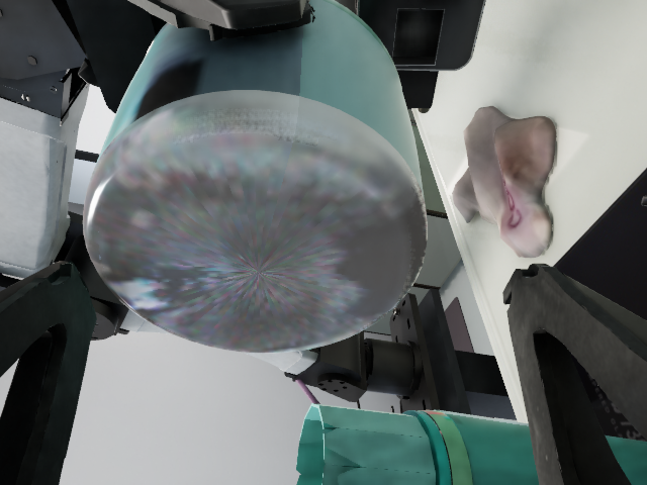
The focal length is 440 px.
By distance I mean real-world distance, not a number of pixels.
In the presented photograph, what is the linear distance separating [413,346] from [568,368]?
460 mm

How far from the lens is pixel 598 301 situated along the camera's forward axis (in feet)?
0.243

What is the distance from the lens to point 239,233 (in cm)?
6.7

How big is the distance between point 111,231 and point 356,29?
5.9 centimetres

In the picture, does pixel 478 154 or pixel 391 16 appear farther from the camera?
pixel 478 154

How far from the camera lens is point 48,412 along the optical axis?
7.8 cm

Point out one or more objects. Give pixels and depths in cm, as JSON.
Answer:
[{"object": "crumpled cloth", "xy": [520, 149], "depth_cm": 45.3}]

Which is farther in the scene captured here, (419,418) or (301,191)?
(419,418)

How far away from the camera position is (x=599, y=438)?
79mm

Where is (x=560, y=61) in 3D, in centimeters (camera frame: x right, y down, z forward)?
(23.5, -18.1, 44.3)

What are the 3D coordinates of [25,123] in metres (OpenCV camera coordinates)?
(-0.162, -0.064, 0.232)

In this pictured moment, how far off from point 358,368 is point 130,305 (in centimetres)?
42.5

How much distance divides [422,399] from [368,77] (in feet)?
1.581

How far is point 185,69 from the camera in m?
0.064

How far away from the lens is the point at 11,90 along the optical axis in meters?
0.217

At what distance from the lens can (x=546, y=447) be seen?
0.081 m

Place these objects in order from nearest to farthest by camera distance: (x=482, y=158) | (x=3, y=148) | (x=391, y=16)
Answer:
(x=391, y=16)
(x=3, y=148)
(x=482, y=158)

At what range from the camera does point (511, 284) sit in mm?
95
